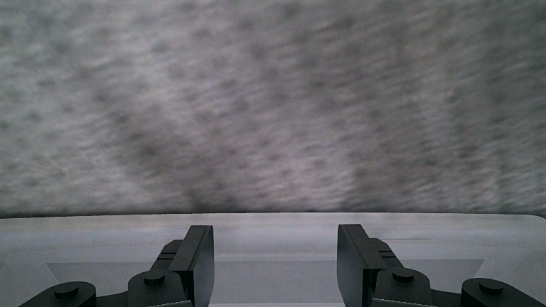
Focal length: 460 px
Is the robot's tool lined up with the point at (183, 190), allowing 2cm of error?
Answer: No.
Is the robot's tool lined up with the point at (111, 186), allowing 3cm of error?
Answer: No.
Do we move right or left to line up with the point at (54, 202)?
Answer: It's left for the point at (54, 202).
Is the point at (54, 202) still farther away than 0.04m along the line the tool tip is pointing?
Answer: No.
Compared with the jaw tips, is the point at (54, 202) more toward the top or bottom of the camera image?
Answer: The point at (54, 202) is nearer the top of the camera image than the jaw tips.
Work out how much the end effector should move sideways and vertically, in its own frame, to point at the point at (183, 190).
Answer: It's 3.2cm to the left and 2.0cm up in the gripper's frame.
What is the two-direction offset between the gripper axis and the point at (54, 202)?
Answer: To line the gripper up with the point at (54, 202) in its own frame, it should move 7.8cm to the left and 1.4cm up.
